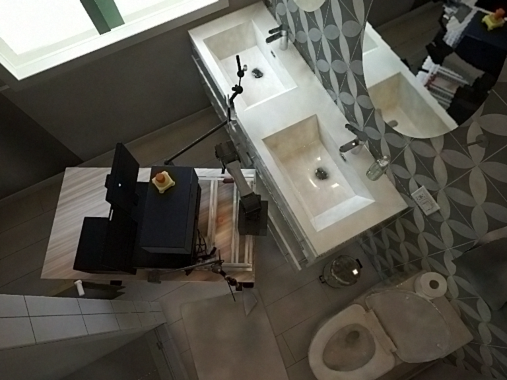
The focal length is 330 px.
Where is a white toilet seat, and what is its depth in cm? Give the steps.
Pixel: (378, 359)
Opposite edges: (313, 373), (385, 328)
Size in pixels = √((385 − 313)² + (373 − 328)²) = 85 px
True size ≈ 45.4 cm
Distance = focal length × true size ÷ size in pixels = 330 × 45.4 ÷ 85 = 176.3 cm
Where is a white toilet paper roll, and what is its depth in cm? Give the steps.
Pixel: (423, 287)
Opposite edges: (415, 289), (446, 281)
Size in pixels = √((446 − 415)² + (289 − 281)²) = 32 px
True size ≈ 14.6 cm
Distance = focal length × true size ÷ size in pixels = 330 × 14.6 ÷ 32 = 150.6 cm
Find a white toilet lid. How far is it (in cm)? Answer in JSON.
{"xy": [416, 320], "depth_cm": 157.8}
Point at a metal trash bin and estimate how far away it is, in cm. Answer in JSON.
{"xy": [344, 274], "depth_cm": 204.5}
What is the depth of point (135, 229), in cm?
160.6
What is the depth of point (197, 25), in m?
1.960
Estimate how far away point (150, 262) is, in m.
1.576
